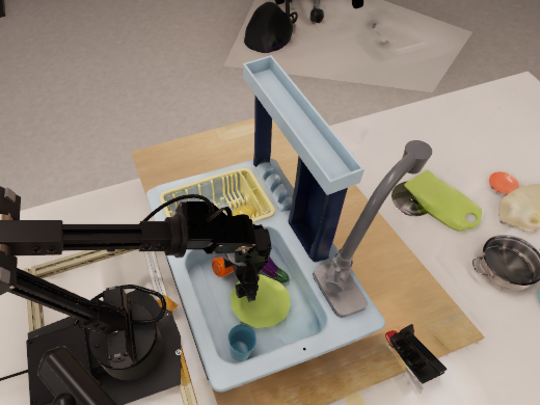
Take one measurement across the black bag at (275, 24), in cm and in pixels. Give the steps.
Physical size ≈ 22.9 cm
Edge pixels: (252, 16), (292, 30)
Size in the image = √((292 − 252)² + (30 − 16)²) = 42 px
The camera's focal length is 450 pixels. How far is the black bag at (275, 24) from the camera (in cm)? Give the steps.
Depth = focal length × physical size ÷ size in the image = 450 × 22.9 ÷ 42 = 245.4 cm
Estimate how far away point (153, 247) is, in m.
0.479
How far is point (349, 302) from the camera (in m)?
0.611
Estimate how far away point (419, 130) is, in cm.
99.5
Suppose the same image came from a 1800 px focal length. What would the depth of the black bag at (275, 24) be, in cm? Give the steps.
Depth = focal length × physical size ÷ size in the image = 1800 × 22.9 ÷ 42 = 981.4 cm
